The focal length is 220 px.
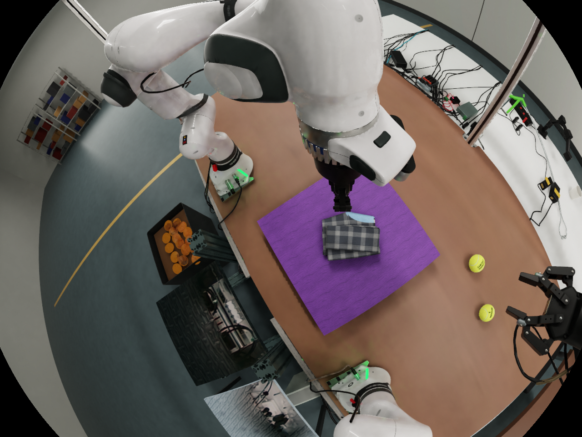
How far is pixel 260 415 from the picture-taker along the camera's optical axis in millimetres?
909

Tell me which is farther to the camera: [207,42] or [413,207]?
[413,207]

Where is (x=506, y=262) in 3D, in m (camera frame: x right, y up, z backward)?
(0.906, -0.185, -0.591)

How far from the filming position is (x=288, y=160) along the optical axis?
3.070 ft

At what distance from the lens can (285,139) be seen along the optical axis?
96.9 cm

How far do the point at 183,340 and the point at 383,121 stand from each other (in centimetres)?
137.0

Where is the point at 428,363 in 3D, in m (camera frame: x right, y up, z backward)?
(0.520, -0.547, -0.586)

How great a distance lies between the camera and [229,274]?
1.670 m

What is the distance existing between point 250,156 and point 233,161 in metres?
0.174

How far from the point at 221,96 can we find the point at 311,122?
1278mm

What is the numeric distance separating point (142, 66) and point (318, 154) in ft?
1.011

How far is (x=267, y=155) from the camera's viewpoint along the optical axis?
96.7 cm

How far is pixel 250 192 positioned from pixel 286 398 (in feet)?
3.642

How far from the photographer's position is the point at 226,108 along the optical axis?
1.129 m

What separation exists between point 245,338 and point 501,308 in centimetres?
119.4

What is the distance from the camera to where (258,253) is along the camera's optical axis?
0.856m

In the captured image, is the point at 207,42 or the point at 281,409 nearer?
the point at 207,42

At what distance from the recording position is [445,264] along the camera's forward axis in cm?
67.3

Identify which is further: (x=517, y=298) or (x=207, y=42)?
(x=517, y=298)

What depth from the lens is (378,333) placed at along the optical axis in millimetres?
672

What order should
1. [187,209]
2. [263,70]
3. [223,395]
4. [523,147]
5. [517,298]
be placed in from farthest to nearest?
[187,209]
[223,395]
[523,147]
[517,298]
[263,70]

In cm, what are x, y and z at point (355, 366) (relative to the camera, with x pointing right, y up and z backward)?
(23.7, -54.4, -65.6)

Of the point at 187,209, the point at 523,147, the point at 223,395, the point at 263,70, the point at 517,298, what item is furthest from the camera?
the point at 187,209
